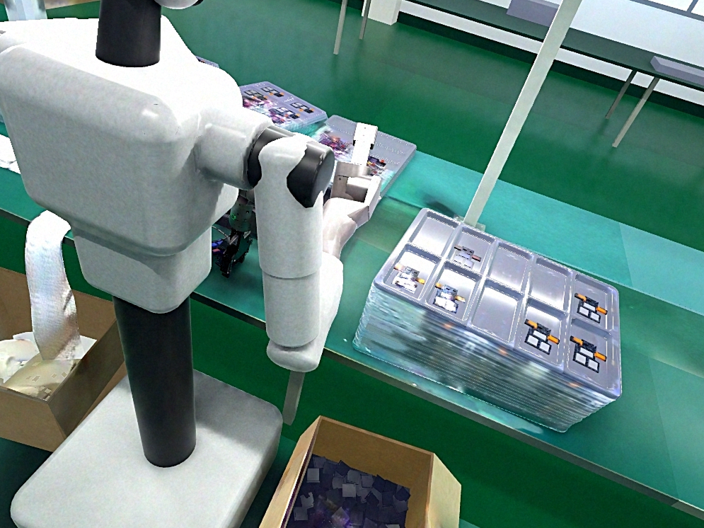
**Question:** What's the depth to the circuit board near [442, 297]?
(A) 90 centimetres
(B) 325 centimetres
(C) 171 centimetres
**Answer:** A

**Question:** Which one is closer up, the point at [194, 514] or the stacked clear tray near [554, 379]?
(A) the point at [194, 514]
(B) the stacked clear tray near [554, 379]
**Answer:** B

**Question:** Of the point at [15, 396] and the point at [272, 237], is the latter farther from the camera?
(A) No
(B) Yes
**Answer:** A

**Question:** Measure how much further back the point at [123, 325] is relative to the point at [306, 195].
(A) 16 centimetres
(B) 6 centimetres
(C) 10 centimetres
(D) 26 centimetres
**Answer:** D

